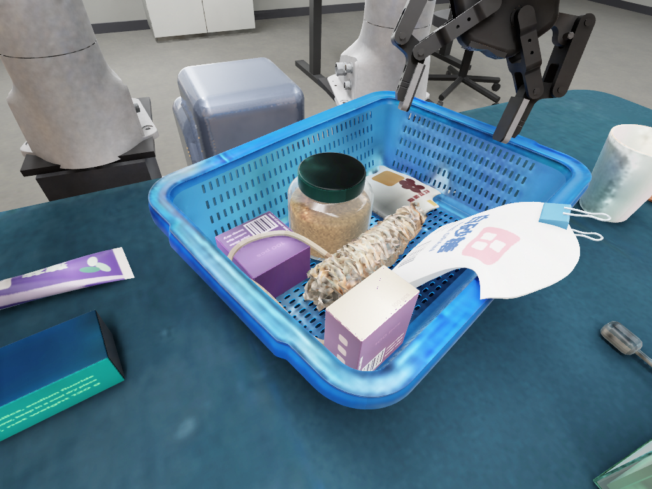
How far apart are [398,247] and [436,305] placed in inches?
2.64

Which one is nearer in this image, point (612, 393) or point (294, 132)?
point (612, 393)

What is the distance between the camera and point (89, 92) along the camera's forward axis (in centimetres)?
47.7

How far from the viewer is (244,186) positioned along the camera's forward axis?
1.244 feet

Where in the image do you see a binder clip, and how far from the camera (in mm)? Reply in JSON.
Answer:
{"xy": [554, 216], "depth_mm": 275}

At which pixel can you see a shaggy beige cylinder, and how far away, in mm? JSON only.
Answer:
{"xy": [395, 227], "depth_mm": 377}

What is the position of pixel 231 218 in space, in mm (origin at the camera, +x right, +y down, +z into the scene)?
(-98, -27, 381)

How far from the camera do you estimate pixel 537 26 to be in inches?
11.07

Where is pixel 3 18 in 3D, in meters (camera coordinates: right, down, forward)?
(-0.349, -0.245, 0.398)

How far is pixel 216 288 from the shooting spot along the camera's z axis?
0.25 meters

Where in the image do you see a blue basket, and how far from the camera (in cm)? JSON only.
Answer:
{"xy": [441, 314], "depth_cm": 23.3}

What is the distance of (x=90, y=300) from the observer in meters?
0.36

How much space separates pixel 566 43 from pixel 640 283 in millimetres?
270

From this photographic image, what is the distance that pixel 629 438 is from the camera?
0.28 meters

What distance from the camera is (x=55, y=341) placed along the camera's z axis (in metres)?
0.28

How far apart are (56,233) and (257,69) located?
0.49 metres

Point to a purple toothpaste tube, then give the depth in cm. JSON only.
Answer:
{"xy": [70, 270], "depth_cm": 36.6}

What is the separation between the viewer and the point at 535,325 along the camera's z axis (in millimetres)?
353

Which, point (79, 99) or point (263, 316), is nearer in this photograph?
point (263, 316)

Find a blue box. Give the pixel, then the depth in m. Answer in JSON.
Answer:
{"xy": [85, 351], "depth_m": 0.278}

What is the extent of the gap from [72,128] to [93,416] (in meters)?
0.38

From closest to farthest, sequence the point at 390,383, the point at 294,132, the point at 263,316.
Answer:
the point at 390,383 < the point at 263,316 < the point at 294,132
